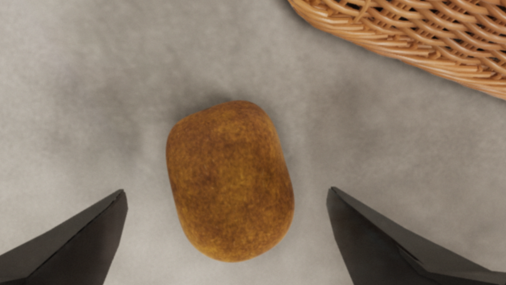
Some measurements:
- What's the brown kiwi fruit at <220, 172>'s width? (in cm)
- I'd estimate 5.1 cm.
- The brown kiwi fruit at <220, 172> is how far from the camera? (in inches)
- Approximately 4.6 in.
